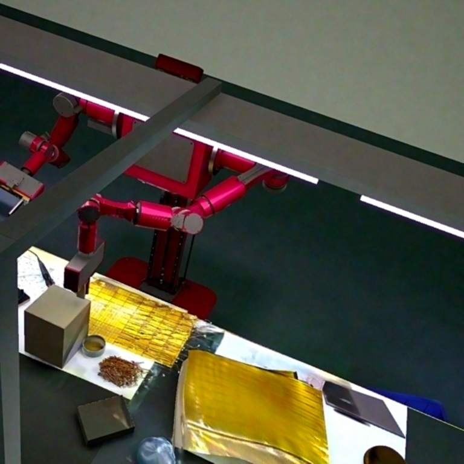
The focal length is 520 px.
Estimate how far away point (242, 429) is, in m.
1.489
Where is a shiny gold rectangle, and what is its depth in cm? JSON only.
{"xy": [219, 391], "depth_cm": 157.7}
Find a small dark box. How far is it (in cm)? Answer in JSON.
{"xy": [96, 419], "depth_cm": 143.2}
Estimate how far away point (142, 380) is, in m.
1.605
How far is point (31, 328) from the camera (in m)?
1.526
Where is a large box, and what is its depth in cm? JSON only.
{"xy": [63, 328], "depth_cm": 147.3}
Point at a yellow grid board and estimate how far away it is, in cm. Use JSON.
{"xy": [136, 316], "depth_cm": 180.9}
